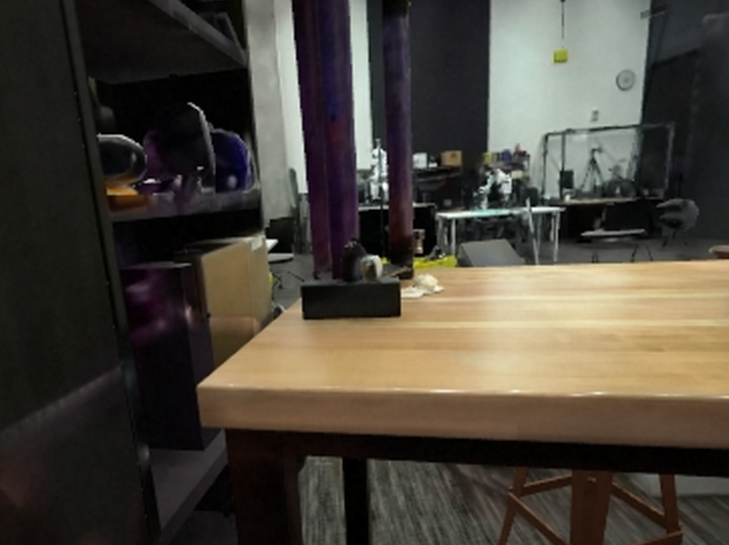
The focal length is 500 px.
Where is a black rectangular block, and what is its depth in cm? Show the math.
Location: (337, 294)
Edges: (350, 241), (350, 317)
Apparent size = 317 − 241 = 76 px
Physical size ≈ 8.8 cm
Distance = focal length × physical size / apparent size = 500 × 8.8 / 76 = 57.9 cm
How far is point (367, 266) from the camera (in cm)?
56.0
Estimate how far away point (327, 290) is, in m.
0.581
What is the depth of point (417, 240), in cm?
70.2
